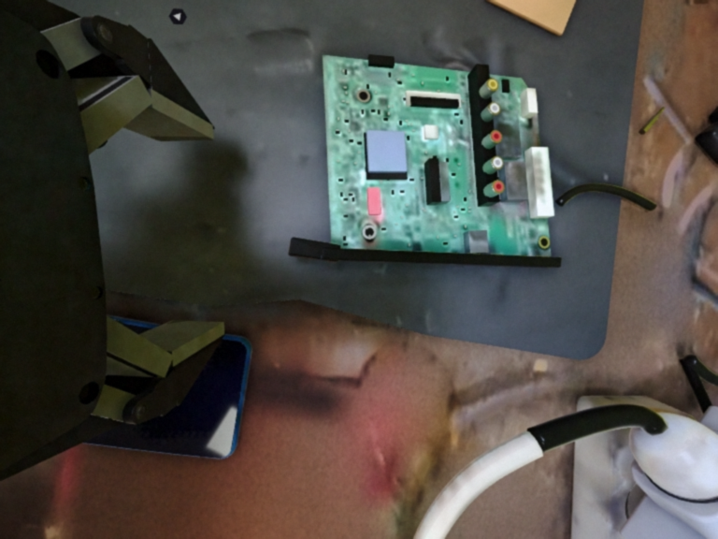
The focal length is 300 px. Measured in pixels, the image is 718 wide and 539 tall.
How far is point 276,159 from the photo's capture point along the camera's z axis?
0.657 ft

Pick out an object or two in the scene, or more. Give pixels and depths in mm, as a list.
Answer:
- green circuit board (428, 147): 195 mm

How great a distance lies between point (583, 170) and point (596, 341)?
122mm

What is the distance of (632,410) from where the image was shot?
150 mm

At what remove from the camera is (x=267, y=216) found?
20.0cm

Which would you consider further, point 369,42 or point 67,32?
point 369,42

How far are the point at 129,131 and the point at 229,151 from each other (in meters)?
0.063

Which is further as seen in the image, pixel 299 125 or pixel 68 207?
pixel 299 125

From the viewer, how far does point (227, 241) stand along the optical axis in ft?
0.652

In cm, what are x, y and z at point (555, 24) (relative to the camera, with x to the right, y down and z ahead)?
(13.5, -16.7, 20.8)

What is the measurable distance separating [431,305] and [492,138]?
11.1cm

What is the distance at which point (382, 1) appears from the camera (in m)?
0.204

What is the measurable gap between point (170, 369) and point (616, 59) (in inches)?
13.01

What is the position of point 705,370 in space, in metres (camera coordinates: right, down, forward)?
(0.247, 0.072, 0.217)

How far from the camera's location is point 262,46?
0.651ft

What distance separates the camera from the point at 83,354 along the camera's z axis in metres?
0.067

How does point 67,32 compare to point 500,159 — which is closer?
point 67,32

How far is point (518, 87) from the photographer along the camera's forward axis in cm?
21.0
